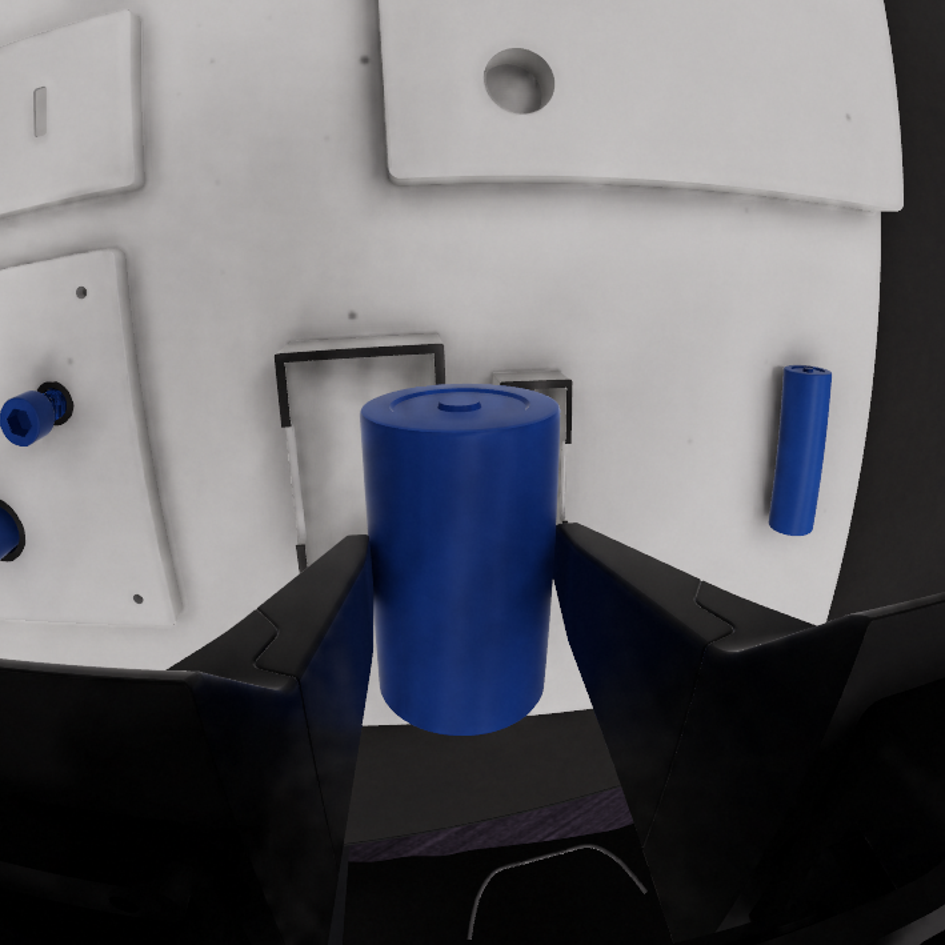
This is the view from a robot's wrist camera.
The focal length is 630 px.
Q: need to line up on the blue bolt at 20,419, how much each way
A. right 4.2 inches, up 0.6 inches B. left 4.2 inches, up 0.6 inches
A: B
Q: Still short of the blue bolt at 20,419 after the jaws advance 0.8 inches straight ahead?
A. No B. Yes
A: B
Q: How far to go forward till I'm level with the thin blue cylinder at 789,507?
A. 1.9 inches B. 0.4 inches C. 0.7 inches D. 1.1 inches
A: A
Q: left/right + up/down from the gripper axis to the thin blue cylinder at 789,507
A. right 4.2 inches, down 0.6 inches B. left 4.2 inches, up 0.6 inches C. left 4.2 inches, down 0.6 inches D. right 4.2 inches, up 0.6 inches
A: A
